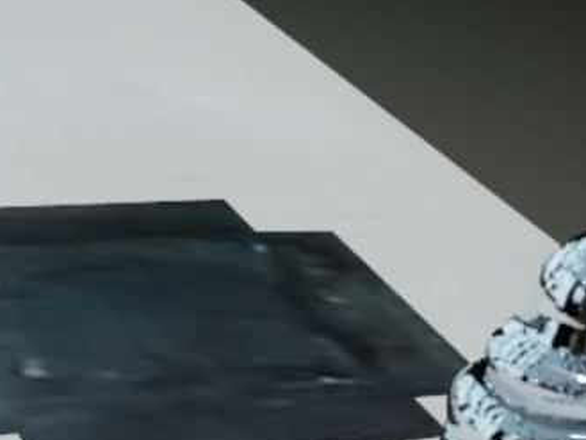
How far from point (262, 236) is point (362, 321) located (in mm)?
58

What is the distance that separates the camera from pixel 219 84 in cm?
60.1

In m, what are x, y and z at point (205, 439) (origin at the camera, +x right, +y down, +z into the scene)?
(-0.020, 0.049, 0.350)

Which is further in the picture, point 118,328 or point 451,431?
point 118,328

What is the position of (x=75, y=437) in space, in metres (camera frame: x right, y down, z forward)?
(-0.048, 0.048, 0.343)

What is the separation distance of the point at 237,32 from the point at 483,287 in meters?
0.255

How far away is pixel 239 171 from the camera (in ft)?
1.690

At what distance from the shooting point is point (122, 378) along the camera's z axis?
37.1 centimetres

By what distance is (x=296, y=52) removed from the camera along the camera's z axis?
0.659 metres

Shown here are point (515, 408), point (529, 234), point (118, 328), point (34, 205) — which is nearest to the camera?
point (515, 408)

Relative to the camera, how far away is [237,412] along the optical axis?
1.192 feet

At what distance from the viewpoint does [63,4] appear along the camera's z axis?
676mm

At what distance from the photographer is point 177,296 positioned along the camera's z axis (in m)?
0.418

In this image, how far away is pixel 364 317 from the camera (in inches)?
16.61

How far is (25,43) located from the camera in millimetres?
614

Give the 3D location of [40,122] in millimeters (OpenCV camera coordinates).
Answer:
(-86, -33, 532)

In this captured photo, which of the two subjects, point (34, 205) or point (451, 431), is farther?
point (34, 205)

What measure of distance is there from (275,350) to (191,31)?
295 millimetres

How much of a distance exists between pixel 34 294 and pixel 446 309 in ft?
0.376

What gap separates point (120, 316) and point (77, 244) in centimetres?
4.5

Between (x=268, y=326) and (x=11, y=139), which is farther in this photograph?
(x=11, y=139)

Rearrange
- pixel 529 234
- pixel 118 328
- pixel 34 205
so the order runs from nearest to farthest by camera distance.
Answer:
pixel 118 328 → pixel 34 205 → pixel 529 234

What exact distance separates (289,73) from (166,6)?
9.6 centimetres
